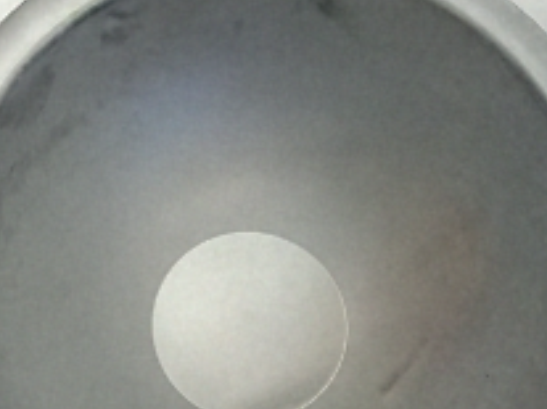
| depth to the gray sink bowl at (262, 225) (m) | 0.416 |
| depth reading for the surface at (537, 249) (m) | 0.383 |
| the surface at (323, 120) observed depth (m) | 0.408 |
| straight-line distance the gray sink bowl at (262, 225) to the surface at (545, 135) (m) | 0.081 |
